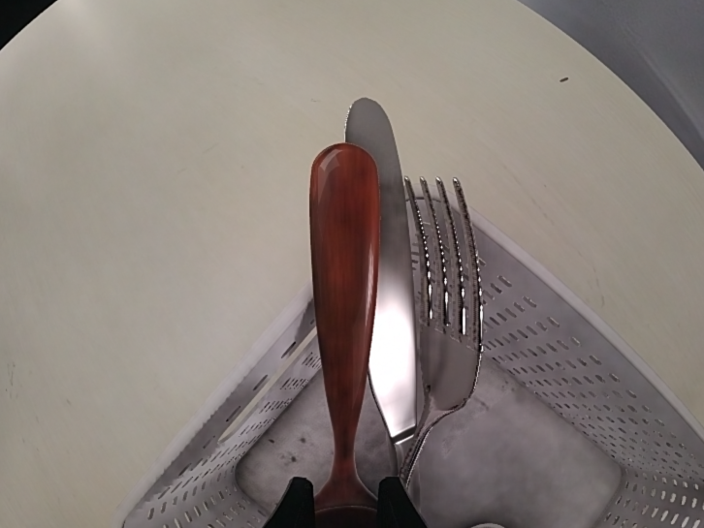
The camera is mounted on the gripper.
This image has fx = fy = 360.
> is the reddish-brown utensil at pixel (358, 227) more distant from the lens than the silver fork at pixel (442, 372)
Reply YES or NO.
NO
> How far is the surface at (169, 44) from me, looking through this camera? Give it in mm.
233 mm
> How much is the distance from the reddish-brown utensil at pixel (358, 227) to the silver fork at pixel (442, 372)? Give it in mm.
53 mm
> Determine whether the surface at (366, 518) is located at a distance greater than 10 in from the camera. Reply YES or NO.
NO
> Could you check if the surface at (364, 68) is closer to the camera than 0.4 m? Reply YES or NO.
YES
